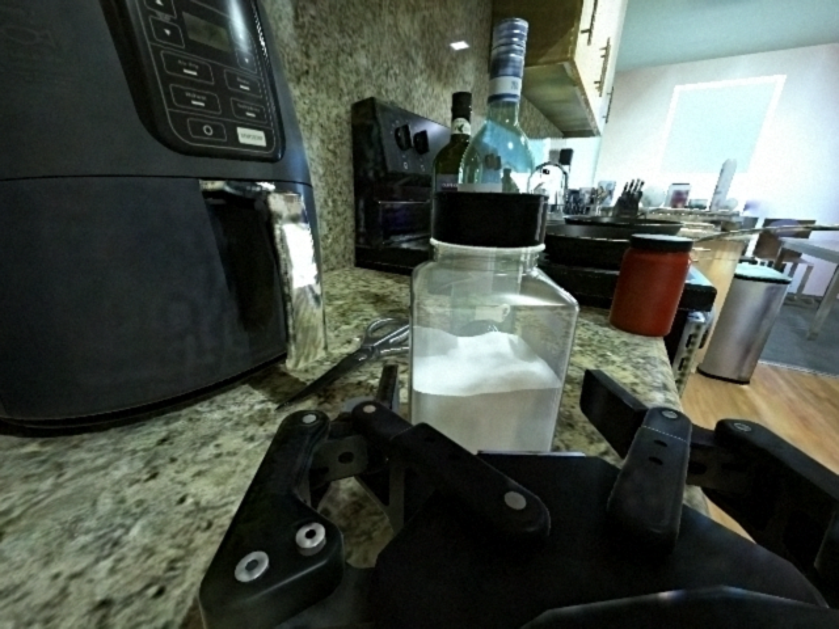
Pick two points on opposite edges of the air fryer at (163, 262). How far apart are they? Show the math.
True size ≈ 15.1 cm
Endpoints: (163, 177), (163, 399)
Size in the image = 399 - 177 = 222 px
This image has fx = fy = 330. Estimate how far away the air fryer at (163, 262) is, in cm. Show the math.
Depth = focal length * true size / size in the image = 330 * 15.1 / 222 = 22.4 cm
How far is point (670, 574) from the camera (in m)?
0.061
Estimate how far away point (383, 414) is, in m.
0.106
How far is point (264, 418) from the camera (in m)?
0.254
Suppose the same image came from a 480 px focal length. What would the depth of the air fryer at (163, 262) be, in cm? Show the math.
Depth = focal length * true size / size in the image = 480 * 15.1 / 222 = 32.6 cm
